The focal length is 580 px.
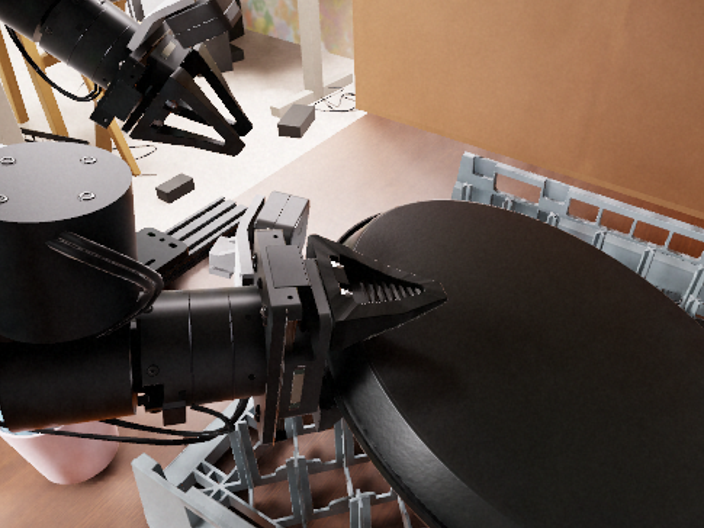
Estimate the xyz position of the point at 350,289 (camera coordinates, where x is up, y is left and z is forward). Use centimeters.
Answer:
(-1.3, 0.0, 31.3)

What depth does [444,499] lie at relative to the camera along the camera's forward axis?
0.271 m

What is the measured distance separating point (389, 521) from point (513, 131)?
1.964ft

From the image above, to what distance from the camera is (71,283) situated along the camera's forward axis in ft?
0.751

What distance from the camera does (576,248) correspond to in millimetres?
505

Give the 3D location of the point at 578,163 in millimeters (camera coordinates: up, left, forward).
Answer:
(150, -337, 815)

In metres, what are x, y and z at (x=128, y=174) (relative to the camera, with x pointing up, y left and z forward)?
(0.036, 0.086, 0.238)

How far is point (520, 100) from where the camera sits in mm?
814

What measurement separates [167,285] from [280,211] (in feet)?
1.224

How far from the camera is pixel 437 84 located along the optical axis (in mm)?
885

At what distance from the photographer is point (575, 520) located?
269 millimetres

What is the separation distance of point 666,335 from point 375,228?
0.817 feet

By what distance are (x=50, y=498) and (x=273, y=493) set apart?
173 mm

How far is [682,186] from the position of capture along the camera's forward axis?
0.739m

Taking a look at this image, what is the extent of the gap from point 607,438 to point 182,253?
500 mm

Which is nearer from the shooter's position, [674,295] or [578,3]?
[674,295]

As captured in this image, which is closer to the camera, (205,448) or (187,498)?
(187,498)

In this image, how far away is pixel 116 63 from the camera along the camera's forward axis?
444mm

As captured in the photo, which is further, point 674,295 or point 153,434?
point 674,295

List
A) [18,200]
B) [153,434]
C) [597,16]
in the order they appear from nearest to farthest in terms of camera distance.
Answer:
[18,200], [153,434], [597,16]

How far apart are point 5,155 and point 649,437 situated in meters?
0.354

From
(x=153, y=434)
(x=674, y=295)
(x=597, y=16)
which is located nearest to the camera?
(x=153, y=434)

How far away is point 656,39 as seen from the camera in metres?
0.654
